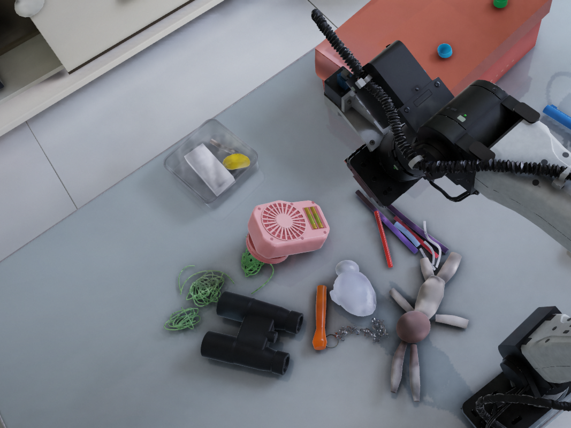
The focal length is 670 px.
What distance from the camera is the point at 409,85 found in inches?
23.57

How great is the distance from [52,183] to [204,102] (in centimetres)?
42.9

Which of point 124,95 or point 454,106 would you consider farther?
point 124,95

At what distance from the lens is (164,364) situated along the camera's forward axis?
38.44 inches

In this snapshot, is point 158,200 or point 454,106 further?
point 158,200

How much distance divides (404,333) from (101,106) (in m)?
1.154

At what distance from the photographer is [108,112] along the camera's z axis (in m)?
1.746

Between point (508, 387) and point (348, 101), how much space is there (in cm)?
43.0

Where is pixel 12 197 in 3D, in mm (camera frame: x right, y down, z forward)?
(-679, -41, 1670)

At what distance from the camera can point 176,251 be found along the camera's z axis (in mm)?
1058

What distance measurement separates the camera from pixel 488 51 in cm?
99.2

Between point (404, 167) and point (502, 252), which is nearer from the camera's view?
point (404, 167)

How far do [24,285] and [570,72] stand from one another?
94.2 cm

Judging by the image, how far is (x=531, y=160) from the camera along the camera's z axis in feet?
1.707

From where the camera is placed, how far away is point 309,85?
3.819 feet

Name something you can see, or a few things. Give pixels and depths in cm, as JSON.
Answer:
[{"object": "green string", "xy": [197, 281], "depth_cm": 101.4}, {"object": "pink toy", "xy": [278, 238], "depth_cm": 95.1}, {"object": "orange stick", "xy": [320, 307], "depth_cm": 96.0}, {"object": "rabbit doll", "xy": [411, 321], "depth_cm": 90.6}, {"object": "black binoculars", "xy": [247, 340], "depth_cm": 93.6}]

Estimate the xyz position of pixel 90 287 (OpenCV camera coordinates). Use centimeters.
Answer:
(-30.5, 11.4, 105.3)

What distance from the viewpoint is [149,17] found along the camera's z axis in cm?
169.9
